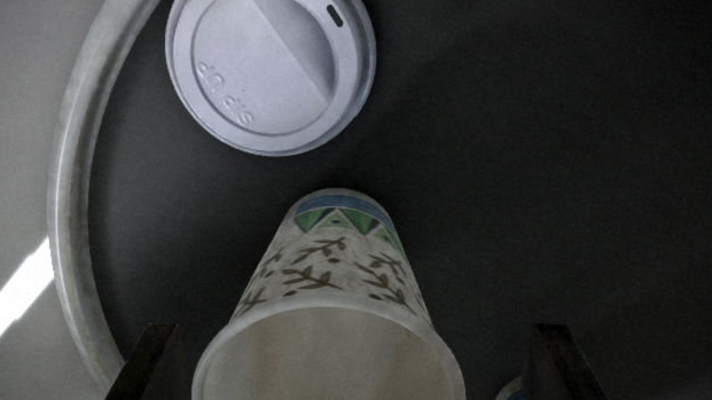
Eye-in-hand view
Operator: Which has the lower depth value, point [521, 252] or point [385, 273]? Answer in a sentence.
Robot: Point [385, 273] is closer to the camera.
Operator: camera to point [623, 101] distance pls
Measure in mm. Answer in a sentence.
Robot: I'd say 248 millimeters.
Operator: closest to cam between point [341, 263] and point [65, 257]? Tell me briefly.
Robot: Should be point [341, 263].
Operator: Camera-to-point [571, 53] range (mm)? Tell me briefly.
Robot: Maybe 239 millimeters.
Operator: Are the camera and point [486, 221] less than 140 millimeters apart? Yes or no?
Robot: No.
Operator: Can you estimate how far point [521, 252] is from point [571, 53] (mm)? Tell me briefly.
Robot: Around 103 millimeters, point to point.
